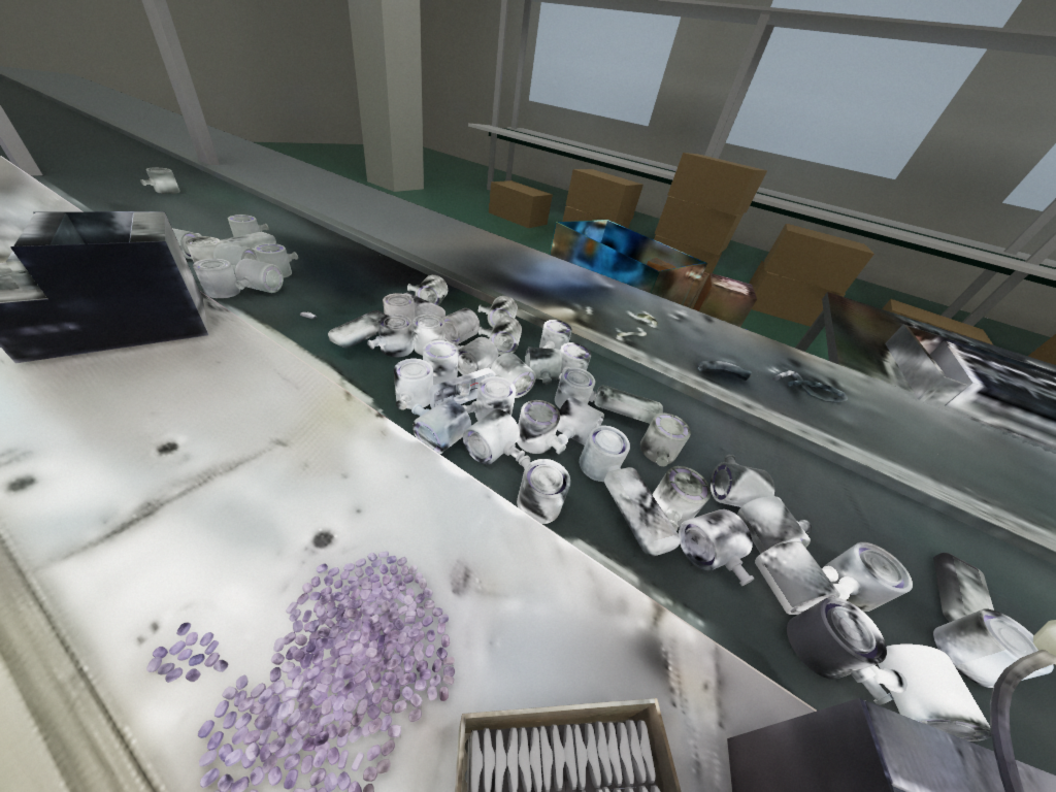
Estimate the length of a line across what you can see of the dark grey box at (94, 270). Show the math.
Real size ≈ 18.9 cm
Endpoints: (85, 211), (106, 350)
Size in pixels = √((106 - 85)² + (350 - 211)²) = 141 px
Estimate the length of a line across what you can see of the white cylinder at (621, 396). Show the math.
Real size ≈ 16.0 cm
Endpoints: (558, 386), (660, 403)
Size in pixels = √((660 - 558)² + (403 - 386)²) = 103 px
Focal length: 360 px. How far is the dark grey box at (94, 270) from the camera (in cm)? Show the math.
Distance from the camera = focal length · real size / size in pixels = 360 · 18.9 / 141 = 48.3 cm
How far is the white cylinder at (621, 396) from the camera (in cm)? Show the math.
Distance from the camera = focal length · real size / size in pixels = 360 · 16.0 / 103 = 55.9 cm
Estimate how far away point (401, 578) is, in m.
0.324
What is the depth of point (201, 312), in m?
0.541
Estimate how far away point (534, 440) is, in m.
0.474
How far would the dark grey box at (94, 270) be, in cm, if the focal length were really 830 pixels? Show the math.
Distance from the camera = focal length · real size / size in pixels = 830 · 18.9 / 141 = 111.3 cm
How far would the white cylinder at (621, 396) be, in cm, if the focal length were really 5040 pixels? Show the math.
Distance from the camera = focal length · real size / size in pixels = 5040 · 16.0 / 103 = 782.9 cm
